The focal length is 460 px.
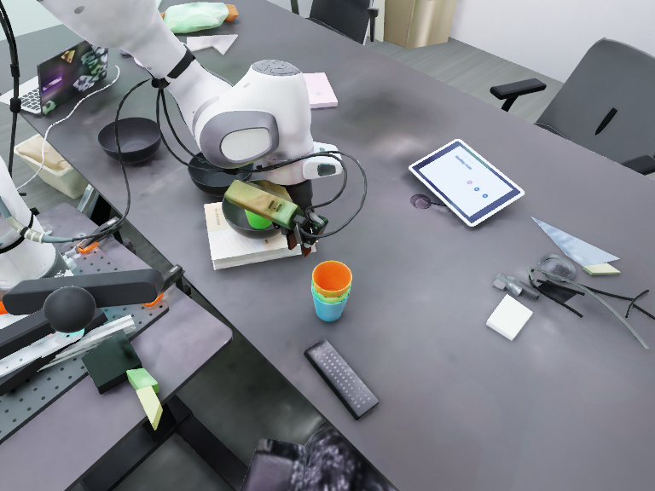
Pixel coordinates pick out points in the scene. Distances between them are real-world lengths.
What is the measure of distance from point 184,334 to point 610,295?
950mm

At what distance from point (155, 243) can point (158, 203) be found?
14.3 cm

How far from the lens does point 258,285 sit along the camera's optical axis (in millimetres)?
1028

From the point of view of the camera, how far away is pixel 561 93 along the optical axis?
76.68 inches

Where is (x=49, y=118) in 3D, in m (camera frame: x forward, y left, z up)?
(1.424, 0.870, 0.398)

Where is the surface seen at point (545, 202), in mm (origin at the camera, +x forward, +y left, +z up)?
(1265, -605, 120)

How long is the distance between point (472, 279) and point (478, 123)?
2.239 ft

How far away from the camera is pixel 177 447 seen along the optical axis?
1.482m

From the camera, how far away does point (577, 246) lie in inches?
45.41

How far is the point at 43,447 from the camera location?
0.754 m

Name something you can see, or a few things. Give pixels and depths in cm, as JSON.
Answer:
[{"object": "white rectangular block", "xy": [507, 324], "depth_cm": 97.8}, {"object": "orange cup", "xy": [332, 276], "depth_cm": 95.0}, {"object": "laptop", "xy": [61, 72], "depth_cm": 135.8}, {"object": "light blue flat triangle", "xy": [568, 242], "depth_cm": 116.2}, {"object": "black remote control", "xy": [344, 378], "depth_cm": 87.6}, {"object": "white-framed tablet", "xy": [481, 199], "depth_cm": 120.7}]

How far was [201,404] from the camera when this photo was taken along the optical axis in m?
1.580

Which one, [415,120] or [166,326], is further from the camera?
[415,120]

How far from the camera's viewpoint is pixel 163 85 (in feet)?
2.201

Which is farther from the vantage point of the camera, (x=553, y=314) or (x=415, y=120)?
(x=415, y=120)

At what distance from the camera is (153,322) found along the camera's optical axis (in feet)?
3.029

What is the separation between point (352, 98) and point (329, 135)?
0.244 meters

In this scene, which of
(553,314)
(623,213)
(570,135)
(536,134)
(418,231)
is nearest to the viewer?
(553,314)
